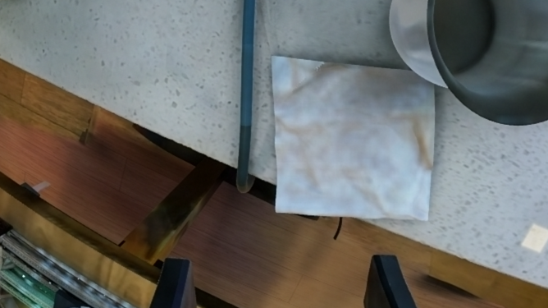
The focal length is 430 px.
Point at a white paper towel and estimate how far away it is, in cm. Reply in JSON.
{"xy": [346, 126], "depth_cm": 31.5}
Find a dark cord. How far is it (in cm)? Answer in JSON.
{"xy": [246, 108], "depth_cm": 30.7}
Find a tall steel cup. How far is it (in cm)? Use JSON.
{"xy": [528, 59], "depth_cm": 20.7}
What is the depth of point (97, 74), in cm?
35.6
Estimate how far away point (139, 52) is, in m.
0.344
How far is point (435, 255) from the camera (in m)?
1.271
